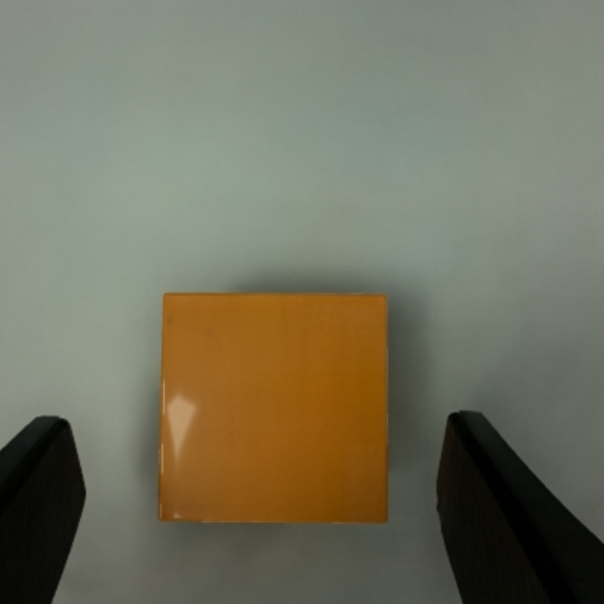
**how far till the fingertips are even with point <452, 91>
(A) 14.4 centimetres
(B) 7.0 centimetres**
B

**how far till the fingertips are even with point <163, 269>
(A) 4.7 centimetres
(B) 8.5 centimetres
(C) 15.5 centimetres
(D) 28.3 centimetres**
A

**Point <163, 269> on the left side of the tool?
(A) Yes
(B) No**
A

